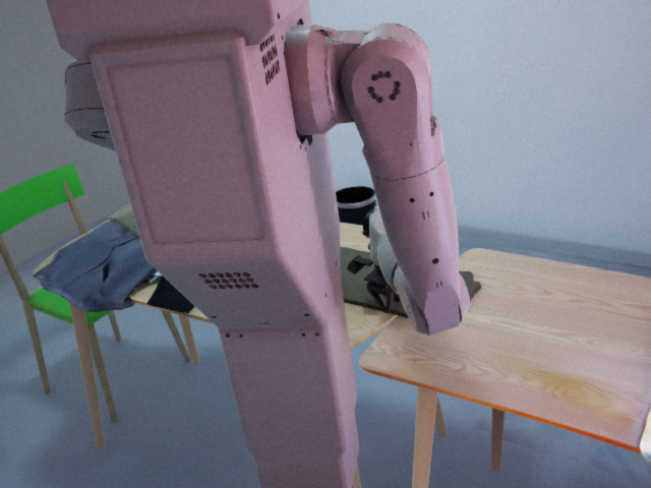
What's the camera depth reading for the green chair at (39, 198)?
(A) 5.28 m
(B) 2.77 m
B
Where along the depth axis is the surface at (605, 385), counting from the camera?
(A) 1.41 m
(B) 0.93 m
A
Relative to the camera, is the gray blue trousers at (101, 268) farther off than the surface at (281, 474)?
(A) No
(B) Yes
B
Depth ordering question: the surface at (397, 321) in front of the surface at (11, 196) relative to the camera?
(A) Yes
(B) No
A
The surface at (529, 275) or the surface at (119, 130), farther from camera?
(A) the surface at (529, 275)
(B) the surface at (119, 130)
A
Depth reading at the surface at (374, 356)?
(A) 2.27 m
(B) 1.61 m
B
